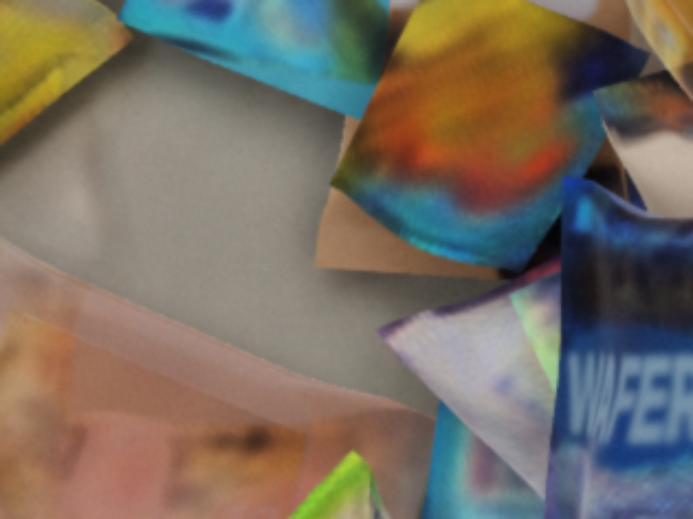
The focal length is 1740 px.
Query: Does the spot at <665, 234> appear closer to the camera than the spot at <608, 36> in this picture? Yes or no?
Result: yes
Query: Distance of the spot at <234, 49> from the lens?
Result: approx. 33.8 centimetres
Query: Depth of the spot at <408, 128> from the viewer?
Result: approx. 31.3 centimetres
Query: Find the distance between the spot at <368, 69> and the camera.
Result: approx. 32.9 centimetres
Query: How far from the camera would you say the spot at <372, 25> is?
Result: approx. 33.0 centimetres
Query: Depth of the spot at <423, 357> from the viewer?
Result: approx. 30.3 centimetres
